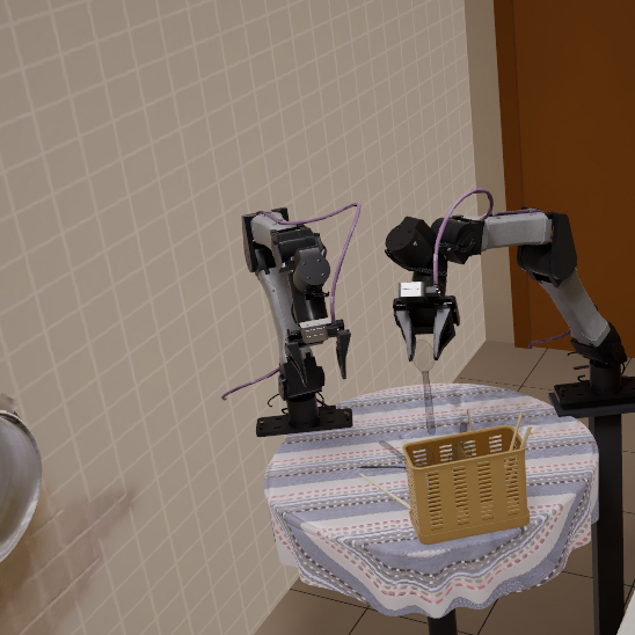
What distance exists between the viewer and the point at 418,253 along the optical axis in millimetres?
1746

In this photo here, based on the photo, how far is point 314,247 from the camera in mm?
1857

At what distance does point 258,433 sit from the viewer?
219.8cm

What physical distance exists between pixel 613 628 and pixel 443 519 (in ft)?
2.713

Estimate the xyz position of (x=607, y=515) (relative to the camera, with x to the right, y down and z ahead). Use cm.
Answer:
(61.9, 42.1, 228.8)

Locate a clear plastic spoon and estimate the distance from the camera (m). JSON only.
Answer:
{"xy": [425, 356], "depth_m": 1.697}

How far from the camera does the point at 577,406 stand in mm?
2199

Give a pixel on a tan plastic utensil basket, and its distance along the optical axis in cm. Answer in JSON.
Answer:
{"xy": [471, 515], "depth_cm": 180.9}

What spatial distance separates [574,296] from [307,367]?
0.535 m

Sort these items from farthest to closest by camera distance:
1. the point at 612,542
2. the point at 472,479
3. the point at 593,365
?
the point at 612,542, the point at 593,365, the point at 472,479

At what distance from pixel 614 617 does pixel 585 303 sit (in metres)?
0.787

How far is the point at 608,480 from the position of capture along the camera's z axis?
2.256 metres

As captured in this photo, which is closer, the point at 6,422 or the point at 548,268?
the point at 6,422

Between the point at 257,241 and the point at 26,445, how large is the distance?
600 mm

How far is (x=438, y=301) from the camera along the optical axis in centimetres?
173.1

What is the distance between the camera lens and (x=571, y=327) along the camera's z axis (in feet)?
6.856

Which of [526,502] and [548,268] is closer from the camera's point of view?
[526,502]

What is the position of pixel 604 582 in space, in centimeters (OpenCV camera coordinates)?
(62.9, 58.1, 235.2)

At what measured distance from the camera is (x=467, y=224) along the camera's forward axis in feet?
5.879
